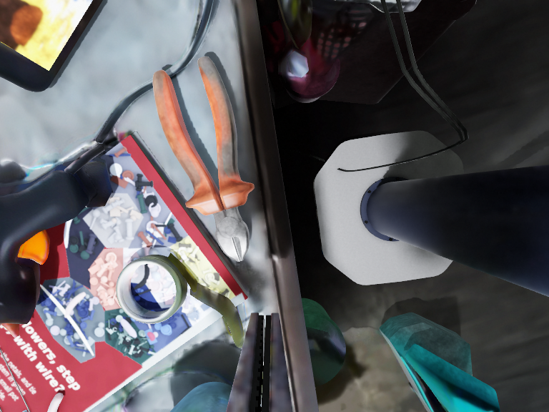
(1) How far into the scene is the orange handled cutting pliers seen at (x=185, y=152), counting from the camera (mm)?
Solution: 186 mm
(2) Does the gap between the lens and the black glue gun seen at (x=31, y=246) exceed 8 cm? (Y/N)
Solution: Y
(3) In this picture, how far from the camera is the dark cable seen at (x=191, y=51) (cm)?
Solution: 19.2 cm
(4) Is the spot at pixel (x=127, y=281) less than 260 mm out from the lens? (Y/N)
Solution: Y
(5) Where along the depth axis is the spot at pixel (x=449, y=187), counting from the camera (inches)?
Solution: 18.0 in
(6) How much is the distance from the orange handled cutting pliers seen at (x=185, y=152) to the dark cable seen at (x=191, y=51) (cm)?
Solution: 8.0 cm
